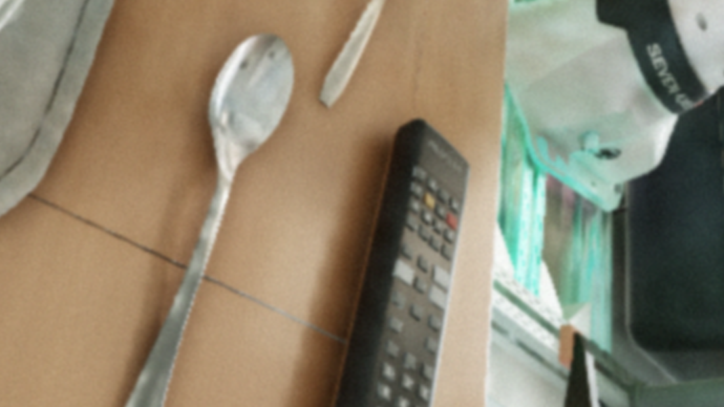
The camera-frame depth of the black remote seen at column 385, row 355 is 13 inches.
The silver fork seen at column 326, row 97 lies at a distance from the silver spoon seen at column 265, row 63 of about 2 inches.
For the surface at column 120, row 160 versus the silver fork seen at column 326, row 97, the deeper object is the silver fork seen at column 326, row 97.
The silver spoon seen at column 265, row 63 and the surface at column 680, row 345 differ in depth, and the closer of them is the silver spoon seen at column 265, row 63.
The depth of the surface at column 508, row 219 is 27 inches.
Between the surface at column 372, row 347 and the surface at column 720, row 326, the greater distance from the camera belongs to the surface at column 720, row 326.
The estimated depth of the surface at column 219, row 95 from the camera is 13 inches.
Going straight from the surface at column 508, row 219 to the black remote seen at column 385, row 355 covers 15 inches.
